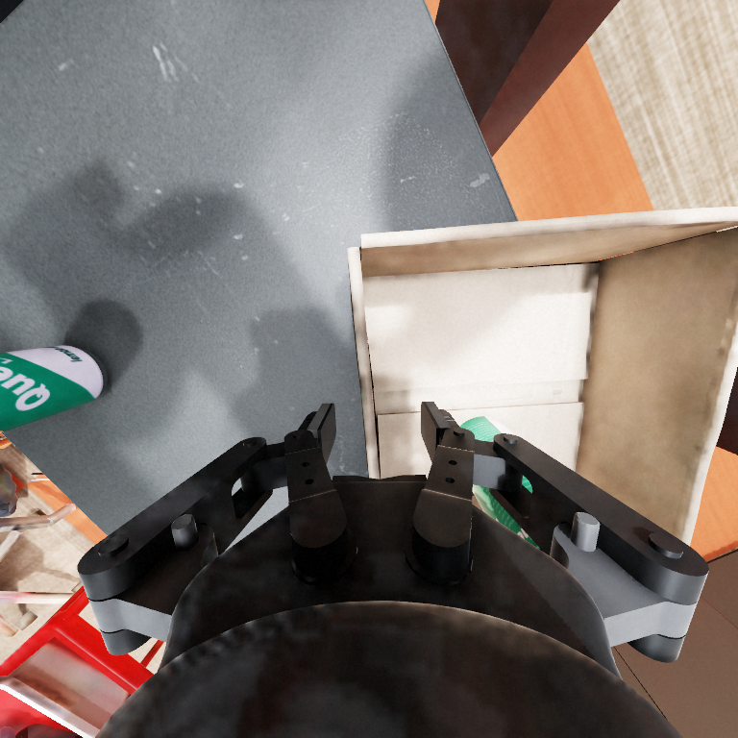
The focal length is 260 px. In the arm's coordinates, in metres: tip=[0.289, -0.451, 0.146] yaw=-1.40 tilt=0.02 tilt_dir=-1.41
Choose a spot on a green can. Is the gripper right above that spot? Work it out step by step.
Green can: pixel (57, 385)
Going straight down, the gripper lands at: (376, 389)
Error right in the image ~ -0.233 m
Error up in the image ~ 0.015 m
Image right, in the arm's axes = (cos(yaw), sin(yaw)) = (cos(-1.40), sin(-1.40)) = (0.170, -0.985)
Image up, in the arm's axes = (-sin(yaw), cos(yaw)) = (0.985, 0.170)
Move = error right * image right + error up * image up = -0.233 * (0.170, -0.985) + 0.015 * (0.985, 0.170) = (-0.025, 0.232) m
Target = tip + move = (0.289, -0.451) + (-0.025, 0.232) = (0.264, -0.219) m
Length of the move = sqrt((-0.025)**2 + 0.232**2) = 0.233 m
Lined up (within 0.02 m)? 0.233 >= 0.02, so no
